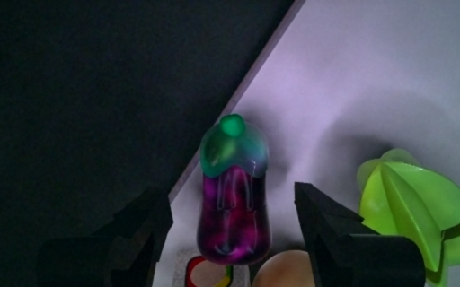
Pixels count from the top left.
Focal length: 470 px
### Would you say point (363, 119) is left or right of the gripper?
Easy: right.

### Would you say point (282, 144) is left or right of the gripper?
Easy: right.

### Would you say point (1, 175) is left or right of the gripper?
Easy: left.

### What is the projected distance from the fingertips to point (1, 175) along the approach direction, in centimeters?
2.4 cm or so.

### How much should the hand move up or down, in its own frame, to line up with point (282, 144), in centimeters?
It's 2.1 cm up in the gripper's frame.

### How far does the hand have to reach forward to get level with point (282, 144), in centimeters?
1.1 cm more.

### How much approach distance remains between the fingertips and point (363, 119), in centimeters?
0.8 cm along the approach axis.

